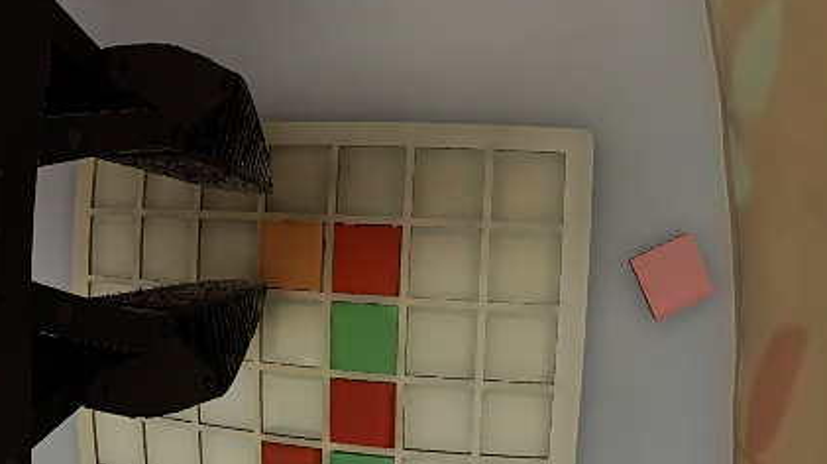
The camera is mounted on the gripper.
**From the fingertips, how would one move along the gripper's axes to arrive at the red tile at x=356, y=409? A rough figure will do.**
right 0.03 m, then down 0.06 m, then forward 0.03 m

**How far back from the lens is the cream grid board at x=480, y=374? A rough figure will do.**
0.22 m

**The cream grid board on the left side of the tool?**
no

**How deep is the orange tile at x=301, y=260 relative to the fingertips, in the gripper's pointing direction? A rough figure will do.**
0.03 m

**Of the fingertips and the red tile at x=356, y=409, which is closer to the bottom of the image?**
the red tile at x=356, y=409

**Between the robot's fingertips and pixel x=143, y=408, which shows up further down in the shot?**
pixel x=143, y=408

